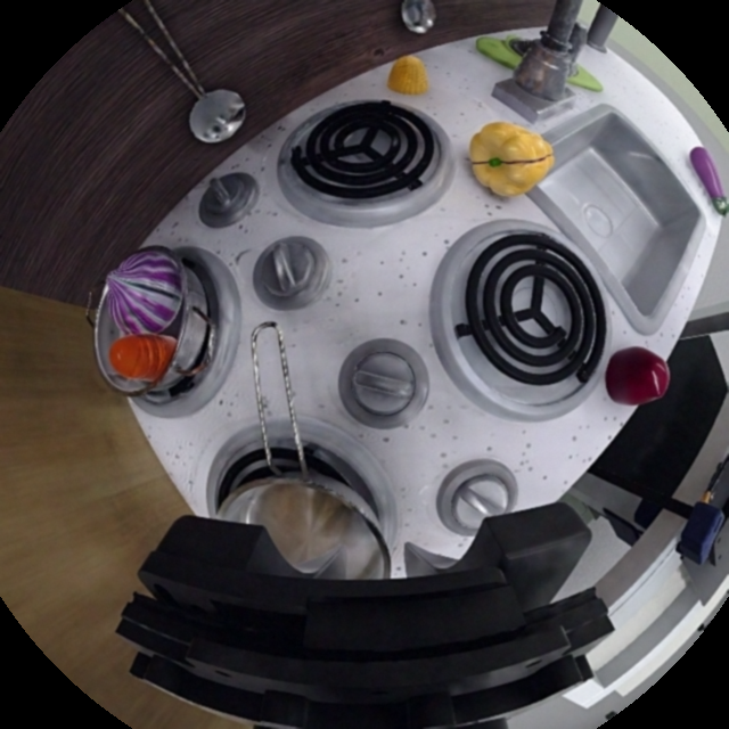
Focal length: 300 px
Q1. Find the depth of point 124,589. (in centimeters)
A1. roughly 9.0 cm

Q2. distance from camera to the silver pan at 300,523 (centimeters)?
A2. roughly 15.5 cm

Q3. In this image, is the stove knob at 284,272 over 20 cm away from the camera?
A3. nope

